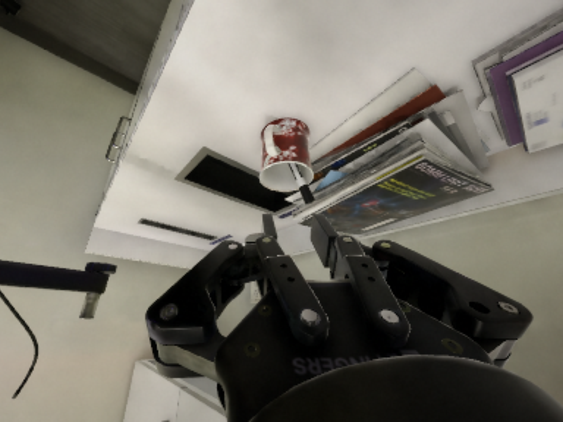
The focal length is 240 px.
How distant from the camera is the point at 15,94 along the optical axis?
80.9cm

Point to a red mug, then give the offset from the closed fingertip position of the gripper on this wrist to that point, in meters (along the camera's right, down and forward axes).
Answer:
[289, 137], offset (0.003, -0.132, 0.214)

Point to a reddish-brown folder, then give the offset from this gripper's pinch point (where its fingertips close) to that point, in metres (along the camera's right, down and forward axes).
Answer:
[386,122], offset (0.159, -0.156, 0.235)

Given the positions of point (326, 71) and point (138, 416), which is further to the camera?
point (138, 416)

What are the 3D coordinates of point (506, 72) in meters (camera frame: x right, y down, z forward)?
(0.267, -0.168, 0.326)

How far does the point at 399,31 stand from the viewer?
298 millimetres

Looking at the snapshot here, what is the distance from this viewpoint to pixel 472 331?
3.60 inches

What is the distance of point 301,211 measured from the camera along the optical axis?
1.730 ft

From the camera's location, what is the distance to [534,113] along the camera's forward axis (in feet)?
1.231

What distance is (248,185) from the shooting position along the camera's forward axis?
0.716 meters

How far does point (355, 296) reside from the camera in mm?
97

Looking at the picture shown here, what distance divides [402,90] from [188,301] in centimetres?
41.1

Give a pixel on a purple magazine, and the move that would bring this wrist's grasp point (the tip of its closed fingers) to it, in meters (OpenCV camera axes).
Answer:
(549,43), offset (0.282, -0.195, 0.124)

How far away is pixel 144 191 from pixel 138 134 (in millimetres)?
243

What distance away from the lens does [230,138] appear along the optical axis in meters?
0.443

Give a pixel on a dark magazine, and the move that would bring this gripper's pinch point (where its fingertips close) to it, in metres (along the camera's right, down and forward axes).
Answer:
(421, 182), offset (0.208, -0.056, 0.226)

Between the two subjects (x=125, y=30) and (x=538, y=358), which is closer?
(x=538, y=358)

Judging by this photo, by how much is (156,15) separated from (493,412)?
1.386 m

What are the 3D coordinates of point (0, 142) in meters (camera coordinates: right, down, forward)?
(-1.042, -0.253, 0.738)

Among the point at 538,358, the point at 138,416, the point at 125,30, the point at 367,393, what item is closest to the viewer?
the point at 367,393

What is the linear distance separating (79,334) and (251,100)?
99.0 cm
